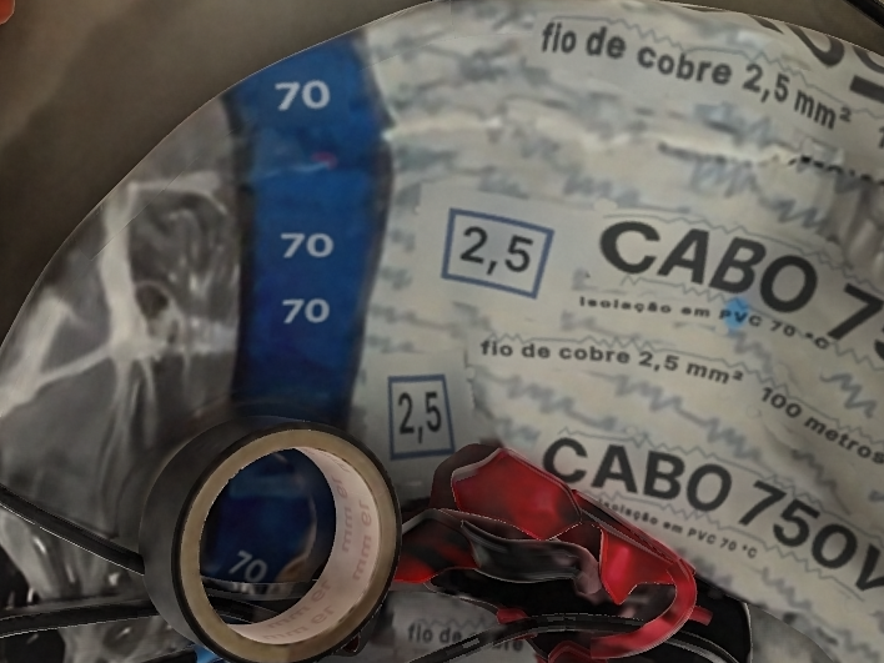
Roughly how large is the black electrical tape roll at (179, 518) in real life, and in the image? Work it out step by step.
True size ≈ 4.3 cm
Edge pixels: (156, 481), (385, 596)
Size in the image = √((385 − 156)² + (596 − 481)²) = 256 px
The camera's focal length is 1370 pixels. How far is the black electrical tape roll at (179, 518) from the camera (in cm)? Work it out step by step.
Depth = focal length × true size / size in the image = 1370 × 4.3 / 256 = 23.0 cm
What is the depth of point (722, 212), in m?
0.23
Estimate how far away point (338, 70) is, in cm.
22.6
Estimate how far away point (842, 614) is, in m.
0.25
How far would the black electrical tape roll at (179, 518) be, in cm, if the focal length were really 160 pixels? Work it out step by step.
Depth = focal length × true size / size in the image = 160 × 4.3 / 256 = 2.7 cm
